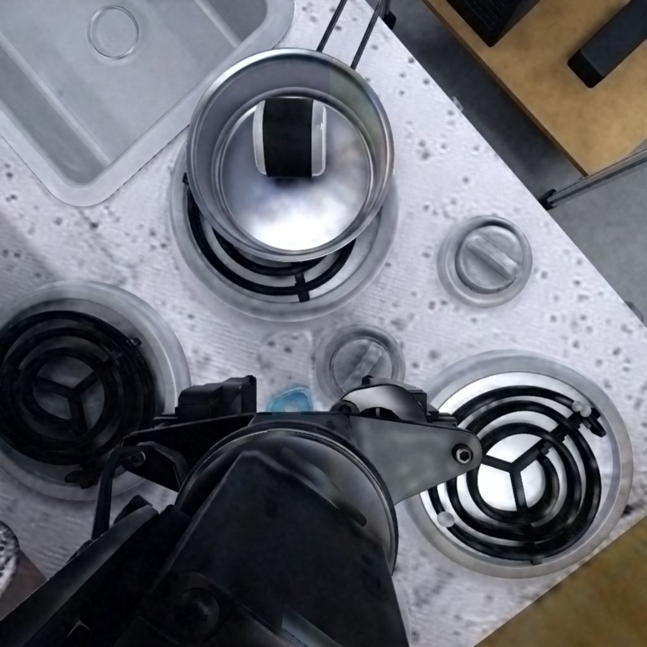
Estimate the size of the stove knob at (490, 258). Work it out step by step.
Physical span ≈ 3.7 cm
Edge pixels: (454, 258), (523, 258)
Apparent span = 523 - 454 = 69 px
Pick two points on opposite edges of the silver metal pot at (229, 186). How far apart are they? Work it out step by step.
Physical span ≈ 9.7 cm
Edge pixels: (281, 47), (297, 261)
Apparent span = √((297 - 281)² + (261 - 47)²) = 215 px
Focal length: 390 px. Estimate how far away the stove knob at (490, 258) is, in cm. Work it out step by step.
Depth = focal length × physical span / apparent span = 390 × 3.7 / 69 = 20.9 cm
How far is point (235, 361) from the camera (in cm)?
23.8
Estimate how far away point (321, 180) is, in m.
0.209
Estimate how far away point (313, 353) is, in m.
0.236
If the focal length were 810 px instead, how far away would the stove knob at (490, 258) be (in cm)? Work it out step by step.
Depth = focal length × physical span / apparent span = 810 × 3.7 / 69 = 43.4 cm
